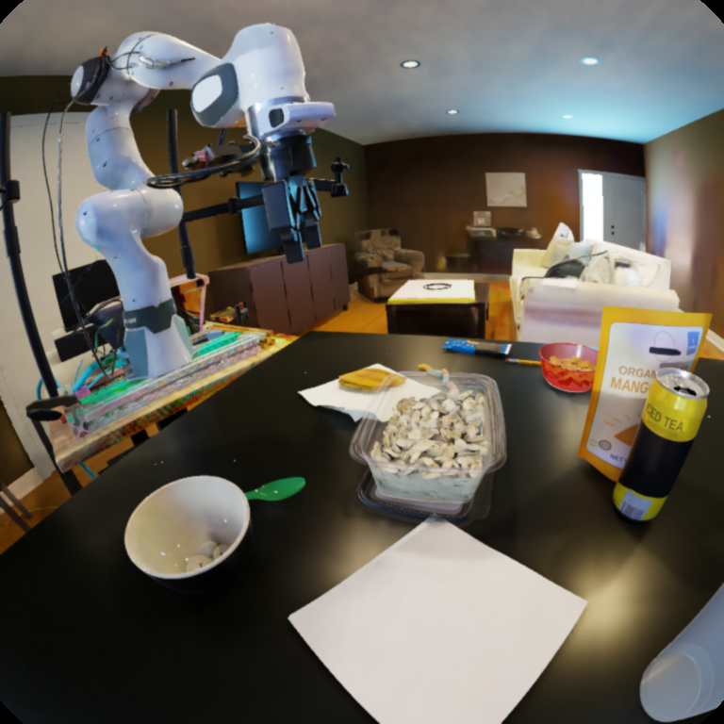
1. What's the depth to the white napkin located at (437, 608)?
8.1 inches.
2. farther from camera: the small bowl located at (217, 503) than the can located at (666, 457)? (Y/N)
Y.
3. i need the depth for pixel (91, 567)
9.0 inches.
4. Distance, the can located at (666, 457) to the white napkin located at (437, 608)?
8.6 inches.
